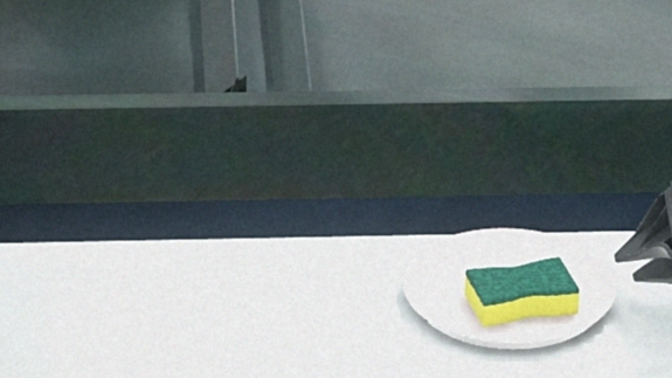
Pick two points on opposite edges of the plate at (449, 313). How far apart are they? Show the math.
Physical size ~ 18.6 cm
Edges: (403, 289), (615, 289)
Size in pixels = 615 - 403 = 212 px
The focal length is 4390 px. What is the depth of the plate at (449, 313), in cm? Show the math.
Distance from the camera = focal length * physical size / size in pixels = 4390 * 18.6 / 212 = 385.2 cm
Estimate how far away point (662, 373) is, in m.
3.763
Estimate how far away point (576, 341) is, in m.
3.802
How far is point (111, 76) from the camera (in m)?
4.322
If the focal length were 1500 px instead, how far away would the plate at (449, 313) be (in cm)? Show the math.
Distance from the camera = focal length * physical size / size in pixels = 1500 * 18.6 / 212 = 131.6 cm
